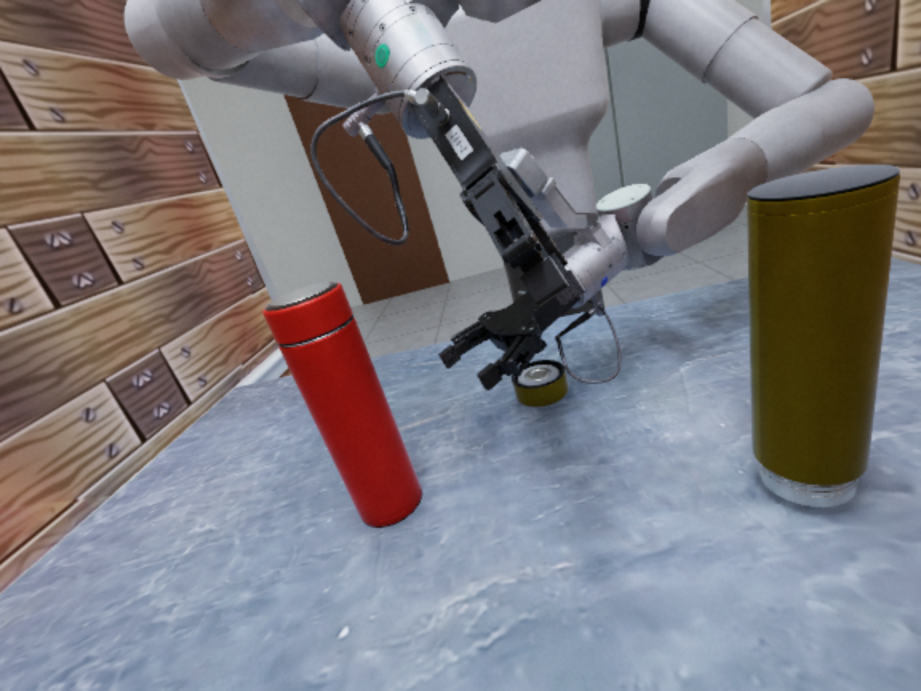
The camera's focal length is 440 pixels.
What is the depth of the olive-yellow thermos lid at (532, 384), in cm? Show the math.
Real size ≈ 6.4 cm
Opposite edges: (513, 388), (567, 378)
Apparent size = √((567 − 513)² + (388 − 378)²) = 55 px
Distance = focal length × real size / apparent size = 440 × 6.4 / 55 = 51.2 cm
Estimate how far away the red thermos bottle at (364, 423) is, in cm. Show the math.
Real size ≈ 6.3 cm
Opposite edges: (323, 440), (391, 413)
Apparent size = √((391 − 323)² + (440 − 413)²) = 73 px
Distance = focal length × real size / apparent size = 440 × 6.3 / 73 = 38.0 cm
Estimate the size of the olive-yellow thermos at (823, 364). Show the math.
Real size ≈ 22.0 cm
Opposite edges: (823, 169), (823, 507)
Apparent size = 507 − 169 = 338 px
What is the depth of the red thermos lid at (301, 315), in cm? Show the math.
Real size ≈ 6.2 cm
Opposite edges: (270, 328), (346, 298)
Apparent size = √((346 − 270)² + (328 − 298)²) = 82 px
Distance = focal length × real size / apparent size = 440 × 6.2 / 82 = 33.3 cm
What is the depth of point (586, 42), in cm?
60.4
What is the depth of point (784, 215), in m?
0.235
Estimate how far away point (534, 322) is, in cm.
41.9
